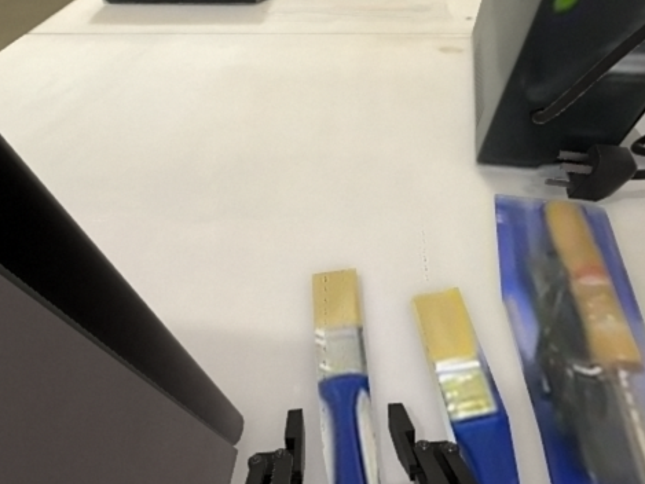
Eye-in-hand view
the blue handled paint brush located at column 343, row 398 distance from fingertips: 1.2 centimetres
Tool tip up/down in camera frame to point column 491, row 128: up
point column 620, row 272 vertical displacement from gripper boresight, wrist camera: up 5.8 centimetres
point column 491, row 128 forward offset from fingertips along the gripper's axis: 13.3 centimetres
